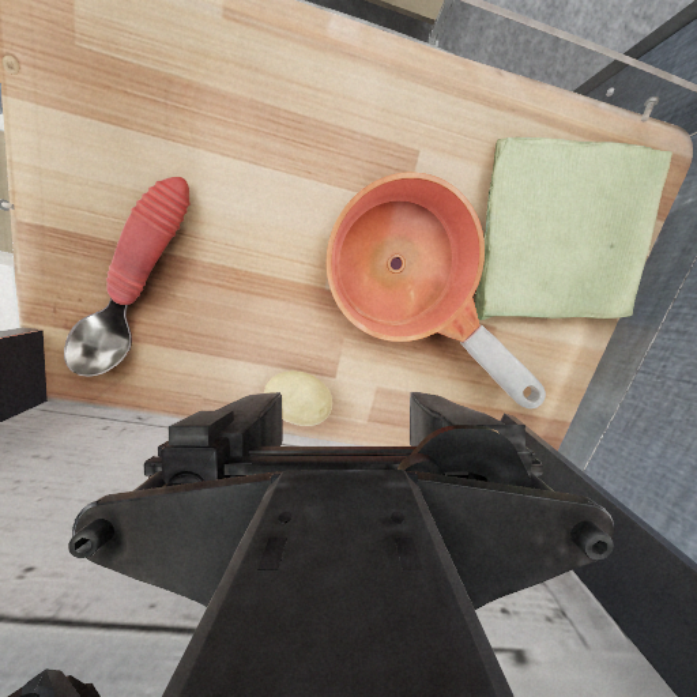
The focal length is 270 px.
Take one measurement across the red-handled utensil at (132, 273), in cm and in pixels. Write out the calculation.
Actual size ≈ 13.3 cm
Endpoints: (82, 375), (181, 177)
Size in pixels = sqrt((181 - 82)^2 + (375 - 177)^2) = 221 px
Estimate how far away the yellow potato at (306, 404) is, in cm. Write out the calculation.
Actual size ≈ 3.9 cm
Endpoints: (283, 371), (319, 423)
Size in pixels = sqrt((319 - 283)^2 + (423 - 371)^2) = 63 px
Depth = focal length * actual size / size in pixels = 270 * 3.9 / 63 = 16.7 cm
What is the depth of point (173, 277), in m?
0.167
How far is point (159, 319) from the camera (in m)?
0.173
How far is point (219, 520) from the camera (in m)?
0.051
